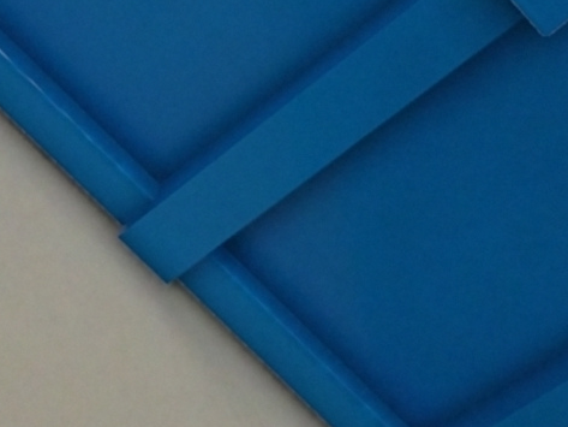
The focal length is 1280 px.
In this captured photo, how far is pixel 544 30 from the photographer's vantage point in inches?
7.71

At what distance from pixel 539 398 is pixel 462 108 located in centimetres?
5.8

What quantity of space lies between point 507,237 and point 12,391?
9.9 centimetres

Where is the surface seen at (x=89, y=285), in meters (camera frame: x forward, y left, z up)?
(0.213, 0.032, -0.012)

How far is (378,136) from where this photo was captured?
0.748ft

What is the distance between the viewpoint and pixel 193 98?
0.748 ft

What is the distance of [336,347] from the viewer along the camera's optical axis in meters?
0.252

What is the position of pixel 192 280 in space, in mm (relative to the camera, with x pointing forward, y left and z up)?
(239, 17, -12)

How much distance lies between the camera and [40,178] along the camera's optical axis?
22.3cm

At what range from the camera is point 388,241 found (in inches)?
9.39

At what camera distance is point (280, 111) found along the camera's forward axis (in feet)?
0.710

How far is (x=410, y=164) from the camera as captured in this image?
23.0 cm

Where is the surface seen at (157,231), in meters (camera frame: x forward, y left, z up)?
(0.230, 0.023, -0.003)

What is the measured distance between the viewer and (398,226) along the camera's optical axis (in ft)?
0.777
